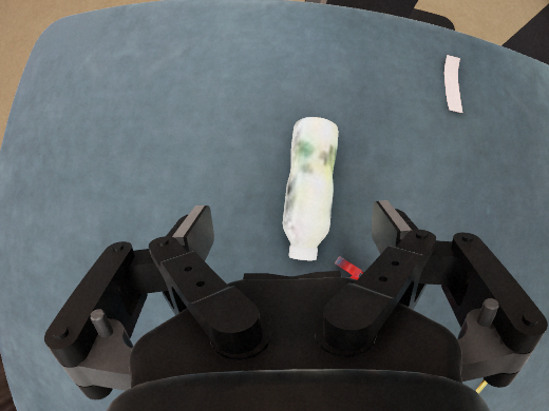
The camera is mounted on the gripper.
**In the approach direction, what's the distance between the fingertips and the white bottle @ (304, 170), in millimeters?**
About 72 millimeters

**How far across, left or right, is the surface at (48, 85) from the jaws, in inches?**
Left 12 inches

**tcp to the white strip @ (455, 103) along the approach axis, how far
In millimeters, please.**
About 141 millimeters

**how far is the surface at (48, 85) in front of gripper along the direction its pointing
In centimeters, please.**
About 15 centimeters

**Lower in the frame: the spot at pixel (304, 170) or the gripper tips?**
The gripper tips

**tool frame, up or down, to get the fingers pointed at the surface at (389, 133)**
Up

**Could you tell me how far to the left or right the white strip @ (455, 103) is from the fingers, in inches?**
Right 7 inches

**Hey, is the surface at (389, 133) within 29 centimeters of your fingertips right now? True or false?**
True

